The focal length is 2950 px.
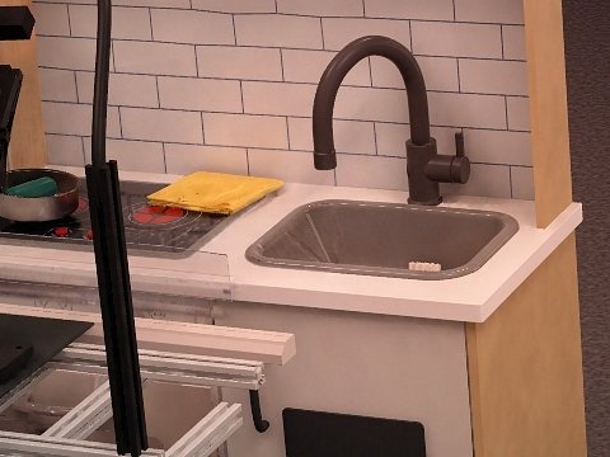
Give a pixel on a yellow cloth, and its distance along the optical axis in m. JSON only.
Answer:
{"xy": [203, 192], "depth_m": 3.061}

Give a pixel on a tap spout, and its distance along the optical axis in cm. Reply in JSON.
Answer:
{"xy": [325, 97], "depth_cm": 288.6}

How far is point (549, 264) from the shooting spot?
2.923 m

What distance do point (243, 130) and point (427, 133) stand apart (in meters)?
0.227

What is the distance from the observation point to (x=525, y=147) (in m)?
2.970

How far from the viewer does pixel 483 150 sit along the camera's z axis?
2.991m

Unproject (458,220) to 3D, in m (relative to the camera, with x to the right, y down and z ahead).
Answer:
(0.154, -0.008, 2.961)

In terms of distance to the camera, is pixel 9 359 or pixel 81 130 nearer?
pixel 9 359

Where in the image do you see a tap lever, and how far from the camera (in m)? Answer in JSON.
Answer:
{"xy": [458, 170], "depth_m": 2.965}

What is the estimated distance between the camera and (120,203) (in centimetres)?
240.5

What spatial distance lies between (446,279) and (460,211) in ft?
0.572

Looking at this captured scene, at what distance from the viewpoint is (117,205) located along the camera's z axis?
2402 mm

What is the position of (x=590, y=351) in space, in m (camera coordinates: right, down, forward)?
(0.412, 0.177, 4.251)

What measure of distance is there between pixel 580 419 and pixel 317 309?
0.372 metres

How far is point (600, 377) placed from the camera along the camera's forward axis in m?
4.157

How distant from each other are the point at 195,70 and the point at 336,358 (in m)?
0.425

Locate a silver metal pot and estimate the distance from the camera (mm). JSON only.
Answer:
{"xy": [65, 198], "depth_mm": 3006}

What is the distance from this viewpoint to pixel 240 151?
3.113 m

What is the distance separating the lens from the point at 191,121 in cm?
312.6

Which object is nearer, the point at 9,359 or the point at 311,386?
the point at 9,359

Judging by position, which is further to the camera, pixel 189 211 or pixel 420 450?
pixel 189 211
